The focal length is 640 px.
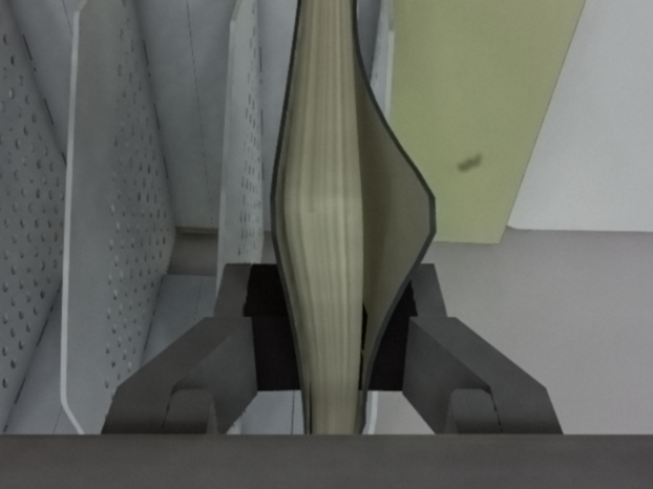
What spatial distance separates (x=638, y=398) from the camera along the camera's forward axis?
0.501 metres

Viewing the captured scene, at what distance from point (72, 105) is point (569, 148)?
1.283ft

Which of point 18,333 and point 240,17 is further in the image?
point 18,333

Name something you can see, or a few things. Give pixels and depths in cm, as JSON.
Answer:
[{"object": "dark blue gray book", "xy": [346, 257], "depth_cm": 8.8}]

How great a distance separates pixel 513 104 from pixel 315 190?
43.7cm

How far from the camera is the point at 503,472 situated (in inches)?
2.73

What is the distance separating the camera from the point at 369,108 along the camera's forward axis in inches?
3.94

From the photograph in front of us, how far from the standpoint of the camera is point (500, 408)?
3.43 inches

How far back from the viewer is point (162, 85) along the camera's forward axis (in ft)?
1.546

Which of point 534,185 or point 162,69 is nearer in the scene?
point 162,69

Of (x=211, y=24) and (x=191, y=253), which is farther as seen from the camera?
(x=191, y=253)

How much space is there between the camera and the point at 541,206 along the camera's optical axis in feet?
1.924

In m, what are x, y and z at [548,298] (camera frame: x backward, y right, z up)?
(-0.564, 0.195, -0.047)

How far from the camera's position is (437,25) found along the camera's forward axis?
1.446 feet

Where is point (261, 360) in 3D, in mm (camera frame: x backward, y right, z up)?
(-111, -11, -20)

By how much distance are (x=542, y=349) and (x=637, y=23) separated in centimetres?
25.7

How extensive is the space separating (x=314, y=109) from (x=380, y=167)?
13 millimetres

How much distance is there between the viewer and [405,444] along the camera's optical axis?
0.074 m
